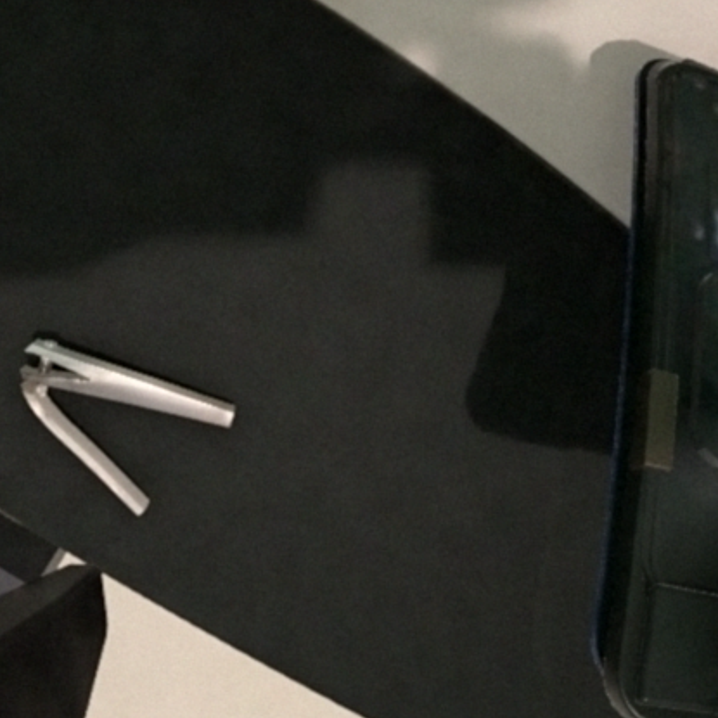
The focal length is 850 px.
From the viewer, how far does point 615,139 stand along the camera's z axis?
0.25 meters

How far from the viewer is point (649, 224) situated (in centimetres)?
19.5

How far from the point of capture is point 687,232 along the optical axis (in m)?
0.19

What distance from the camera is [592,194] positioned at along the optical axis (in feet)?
0.84

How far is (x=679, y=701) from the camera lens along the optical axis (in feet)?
0.50
